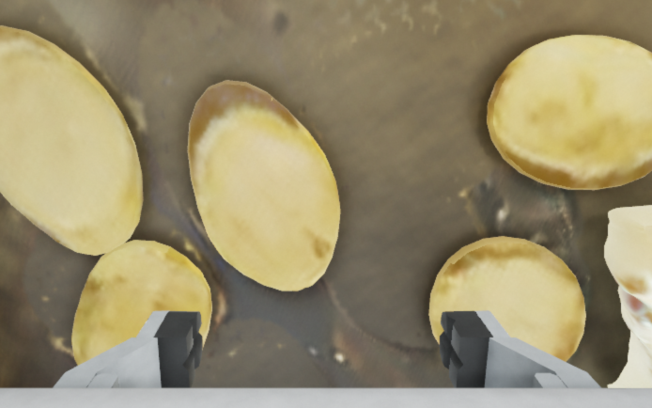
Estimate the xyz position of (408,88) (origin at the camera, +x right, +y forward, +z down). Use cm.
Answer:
(3.9, 20.7, -5.5)

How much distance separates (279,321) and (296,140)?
99 mm

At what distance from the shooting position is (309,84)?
0.671 feet

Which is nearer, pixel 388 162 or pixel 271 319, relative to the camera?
pixel 388 162

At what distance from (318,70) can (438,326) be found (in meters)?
0.142

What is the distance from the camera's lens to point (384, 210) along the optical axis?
8.82 inches

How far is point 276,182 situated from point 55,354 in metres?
0.157

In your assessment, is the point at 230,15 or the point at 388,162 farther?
the point at 388,162

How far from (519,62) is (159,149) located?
0.566ft

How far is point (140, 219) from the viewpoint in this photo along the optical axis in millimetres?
220

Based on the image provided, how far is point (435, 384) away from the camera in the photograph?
25.5 centimetres

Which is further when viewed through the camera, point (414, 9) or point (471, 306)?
point (471, 306)

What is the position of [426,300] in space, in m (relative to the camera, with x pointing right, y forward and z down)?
(0.053, 0.240, 0.050)

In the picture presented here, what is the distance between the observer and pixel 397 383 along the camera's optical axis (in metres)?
0.253

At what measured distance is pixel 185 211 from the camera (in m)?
0.220

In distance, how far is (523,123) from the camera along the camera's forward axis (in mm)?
204

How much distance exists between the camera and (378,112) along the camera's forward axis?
21.0 centimetres

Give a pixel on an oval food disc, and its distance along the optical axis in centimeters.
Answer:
(253, 212), 21.0 centimeters
